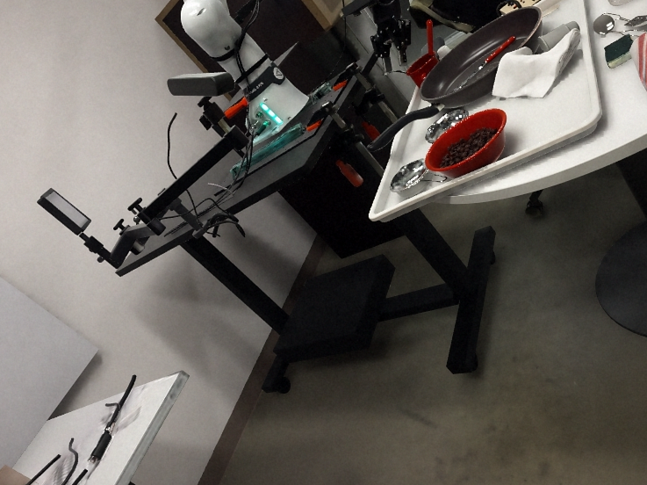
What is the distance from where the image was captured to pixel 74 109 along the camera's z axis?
2082 millimetres

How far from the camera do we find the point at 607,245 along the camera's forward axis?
1.596 metres

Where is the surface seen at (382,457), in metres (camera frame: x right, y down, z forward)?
(0.184, 0.674, 1.595)

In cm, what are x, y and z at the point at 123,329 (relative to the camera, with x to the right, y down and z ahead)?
(-77.3, 33.8, 195.4)

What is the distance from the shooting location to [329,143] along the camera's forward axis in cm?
133.4

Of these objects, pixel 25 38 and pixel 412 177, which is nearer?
pixel 412 177

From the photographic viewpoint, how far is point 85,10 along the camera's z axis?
7.434ft

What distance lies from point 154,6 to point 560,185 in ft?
6.892

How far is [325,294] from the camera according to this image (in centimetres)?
210.3

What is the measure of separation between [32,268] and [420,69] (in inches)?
57.56

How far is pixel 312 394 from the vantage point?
2063mm

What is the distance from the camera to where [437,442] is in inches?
58.96

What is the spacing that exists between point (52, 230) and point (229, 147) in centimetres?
129.7

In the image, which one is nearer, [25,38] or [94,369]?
[94,369]

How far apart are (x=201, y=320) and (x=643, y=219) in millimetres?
1697

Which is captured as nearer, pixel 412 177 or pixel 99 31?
pixel 412 177

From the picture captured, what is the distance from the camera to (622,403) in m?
1.225
